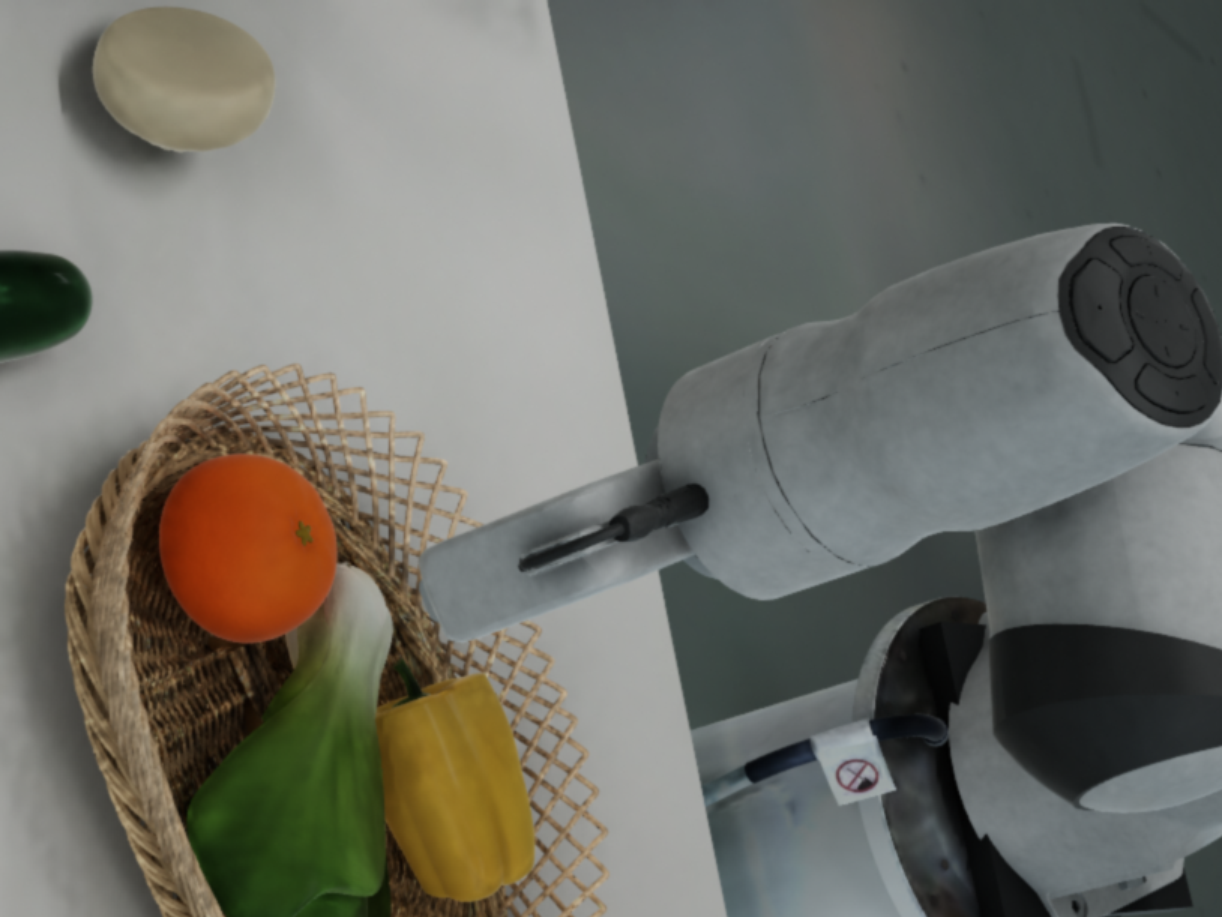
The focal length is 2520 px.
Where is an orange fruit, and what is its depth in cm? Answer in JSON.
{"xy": [252, 509], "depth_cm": 99.3}
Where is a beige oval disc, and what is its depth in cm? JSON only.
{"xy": [219, 101], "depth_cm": 107.4}
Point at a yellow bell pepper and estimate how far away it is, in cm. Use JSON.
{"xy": [457, 760], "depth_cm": 105.2}
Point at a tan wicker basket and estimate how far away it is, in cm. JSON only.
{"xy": [122, 665], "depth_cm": 94.3}
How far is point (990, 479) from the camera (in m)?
0.811
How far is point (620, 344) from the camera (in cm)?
256.3
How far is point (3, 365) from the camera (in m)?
1.025
